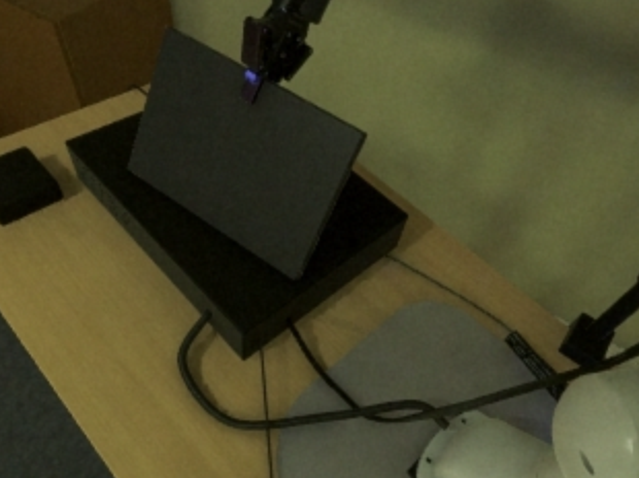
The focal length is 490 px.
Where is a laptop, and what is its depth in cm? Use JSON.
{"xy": [304, 147], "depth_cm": 65.7}
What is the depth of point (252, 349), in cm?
72.4
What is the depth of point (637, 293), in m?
0.70
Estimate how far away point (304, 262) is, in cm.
70.6
